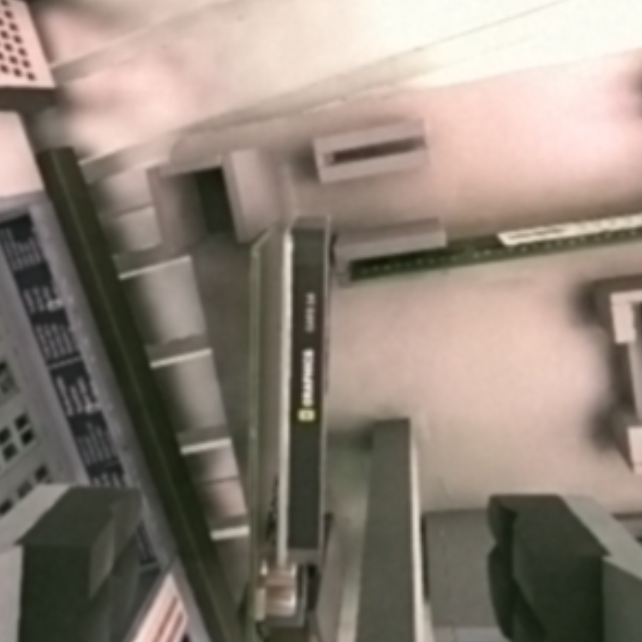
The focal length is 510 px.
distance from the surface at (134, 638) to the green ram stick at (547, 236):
0.192 m.
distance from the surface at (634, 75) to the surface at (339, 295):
0.124 m.
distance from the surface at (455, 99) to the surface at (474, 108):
0.007 m.
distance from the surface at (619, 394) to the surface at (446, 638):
0.095 m.
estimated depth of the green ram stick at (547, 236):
0.152 m.
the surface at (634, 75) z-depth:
0.147 m.
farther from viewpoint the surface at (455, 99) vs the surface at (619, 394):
The surface at (619, 394).
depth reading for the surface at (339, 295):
0.193 m.
